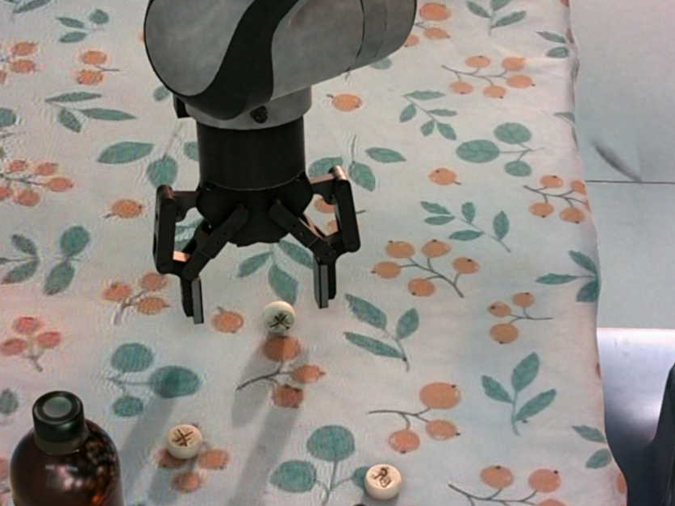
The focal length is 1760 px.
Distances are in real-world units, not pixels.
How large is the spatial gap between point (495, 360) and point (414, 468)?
119 mm

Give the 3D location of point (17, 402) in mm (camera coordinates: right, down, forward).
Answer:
(-225, 105, 1239)

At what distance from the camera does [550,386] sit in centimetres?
125.4

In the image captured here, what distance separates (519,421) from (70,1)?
0.64 m

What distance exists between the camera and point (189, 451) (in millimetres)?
1198

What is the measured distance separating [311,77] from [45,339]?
1.101ft

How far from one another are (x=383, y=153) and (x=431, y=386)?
0.877 ft

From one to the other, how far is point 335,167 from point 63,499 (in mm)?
377

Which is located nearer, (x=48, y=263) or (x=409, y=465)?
(x=409, y=465)

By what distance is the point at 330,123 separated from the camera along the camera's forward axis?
58.41 inches

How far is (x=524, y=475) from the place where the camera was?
119.3 centimetres

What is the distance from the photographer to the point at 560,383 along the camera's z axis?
49.46 inches

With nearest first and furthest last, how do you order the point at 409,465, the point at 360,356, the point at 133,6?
the point at 409,465
the point at 360,356
the point at 133,6

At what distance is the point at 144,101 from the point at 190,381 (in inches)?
13.17

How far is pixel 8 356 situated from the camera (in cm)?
127.3

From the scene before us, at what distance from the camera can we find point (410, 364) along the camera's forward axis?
50.10 inches

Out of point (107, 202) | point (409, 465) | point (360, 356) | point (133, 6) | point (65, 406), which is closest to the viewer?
point (65, 406)

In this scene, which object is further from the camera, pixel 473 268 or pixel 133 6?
pixel 133 6

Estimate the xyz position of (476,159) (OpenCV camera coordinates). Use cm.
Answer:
(11.4, -7.7, 144.8)

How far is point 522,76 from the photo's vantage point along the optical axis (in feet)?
5.04

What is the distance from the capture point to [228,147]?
1.20 metres

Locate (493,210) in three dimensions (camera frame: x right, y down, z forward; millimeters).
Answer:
(123, -34, 1399)
